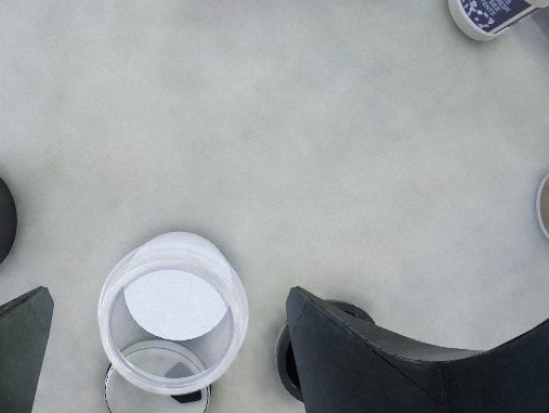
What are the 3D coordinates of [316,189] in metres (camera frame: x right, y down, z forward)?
(0.022, -0.009, 0.222)

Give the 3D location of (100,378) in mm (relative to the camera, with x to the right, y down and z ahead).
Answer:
(-89, 92, 199)

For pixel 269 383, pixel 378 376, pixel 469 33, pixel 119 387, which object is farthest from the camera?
pixel 469 33

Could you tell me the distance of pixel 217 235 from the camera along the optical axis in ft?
0.696

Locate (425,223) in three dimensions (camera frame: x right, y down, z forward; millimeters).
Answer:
(87, 9, 235)

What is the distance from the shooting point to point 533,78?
0.256 m

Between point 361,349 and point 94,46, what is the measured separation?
0.646 ft

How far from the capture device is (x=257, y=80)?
0.218 meters

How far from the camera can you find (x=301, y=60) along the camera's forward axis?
0.223 metres

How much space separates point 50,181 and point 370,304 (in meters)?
0.183

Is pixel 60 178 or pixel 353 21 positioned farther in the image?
pixel 353 21

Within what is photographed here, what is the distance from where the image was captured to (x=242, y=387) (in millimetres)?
213

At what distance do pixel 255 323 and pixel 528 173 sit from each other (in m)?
0.202

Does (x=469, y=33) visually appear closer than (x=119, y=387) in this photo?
No

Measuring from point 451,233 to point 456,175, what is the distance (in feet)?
0.111

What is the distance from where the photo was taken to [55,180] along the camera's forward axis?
7.74 inches

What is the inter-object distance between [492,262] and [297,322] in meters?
0.167

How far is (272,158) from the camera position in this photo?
8.59 inches

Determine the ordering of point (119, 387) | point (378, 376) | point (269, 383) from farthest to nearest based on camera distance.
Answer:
point (269, 383), point (119, 387), point (378, 376)

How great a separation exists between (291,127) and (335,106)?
0.090 ft

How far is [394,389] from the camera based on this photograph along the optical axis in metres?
0.078

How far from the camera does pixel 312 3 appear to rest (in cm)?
22.5
